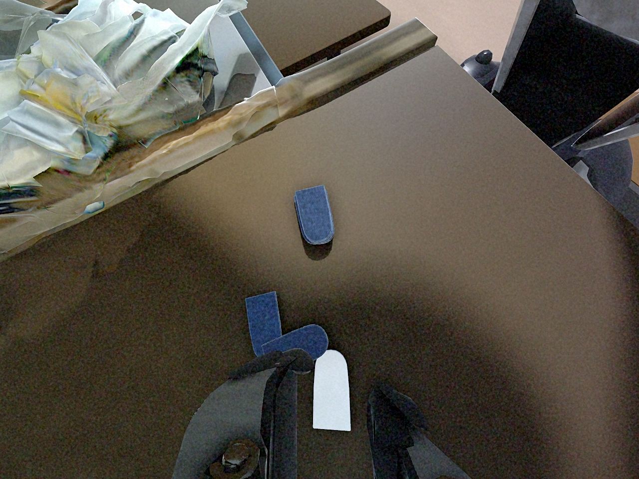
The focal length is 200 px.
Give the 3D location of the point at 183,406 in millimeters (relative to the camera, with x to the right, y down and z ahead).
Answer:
(-78, 96, 114)

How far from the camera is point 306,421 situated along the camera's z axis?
0.106 m

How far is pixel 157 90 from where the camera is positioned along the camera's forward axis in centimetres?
13.6

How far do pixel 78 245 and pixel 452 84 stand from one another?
1.009 feet

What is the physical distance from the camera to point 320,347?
11.1 centimetres

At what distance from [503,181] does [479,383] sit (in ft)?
0.393

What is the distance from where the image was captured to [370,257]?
0.125m

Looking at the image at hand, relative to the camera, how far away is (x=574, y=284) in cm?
11.0

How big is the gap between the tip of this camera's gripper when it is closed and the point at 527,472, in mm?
96

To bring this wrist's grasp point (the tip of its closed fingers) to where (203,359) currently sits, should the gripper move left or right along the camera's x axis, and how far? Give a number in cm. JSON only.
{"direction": "left", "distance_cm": 7.6}

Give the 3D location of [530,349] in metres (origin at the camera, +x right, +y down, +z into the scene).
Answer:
(0.110, 0.057, 0.104)

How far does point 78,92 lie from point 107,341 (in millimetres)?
146

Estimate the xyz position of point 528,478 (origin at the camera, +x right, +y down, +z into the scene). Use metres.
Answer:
(0.096, 0.110, 0.092)

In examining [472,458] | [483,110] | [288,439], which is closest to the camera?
[288,439]

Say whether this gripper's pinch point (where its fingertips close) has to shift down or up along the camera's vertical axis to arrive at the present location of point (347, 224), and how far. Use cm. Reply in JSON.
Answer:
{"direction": "up", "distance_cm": 8.3}

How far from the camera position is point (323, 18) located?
55.4 centimetres

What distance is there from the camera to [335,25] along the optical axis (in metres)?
0.542

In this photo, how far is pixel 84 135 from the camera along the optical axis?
0.116 meters

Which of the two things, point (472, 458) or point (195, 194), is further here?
point (195, 194)

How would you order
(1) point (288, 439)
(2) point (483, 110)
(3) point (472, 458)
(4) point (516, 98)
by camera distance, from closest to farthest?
(1) point (288, 439)
(3) point (472, 458)
(2) point (483, 110)
(4) point (516, 98)

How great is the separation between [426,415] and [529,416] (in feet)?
0.159

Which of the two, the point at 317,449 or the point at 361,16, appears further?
the point at 361,16

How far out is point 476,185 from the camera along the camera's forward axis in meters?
0.130

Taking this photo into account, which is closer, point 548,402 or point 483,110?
point 548,402

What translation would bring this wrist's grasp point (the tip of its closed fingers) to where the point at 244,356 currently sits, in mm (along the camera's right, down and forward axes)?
(-51, -4, 31)

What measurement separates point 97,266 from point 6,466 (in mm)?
118

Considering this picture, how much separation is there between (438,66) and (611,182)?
674mm
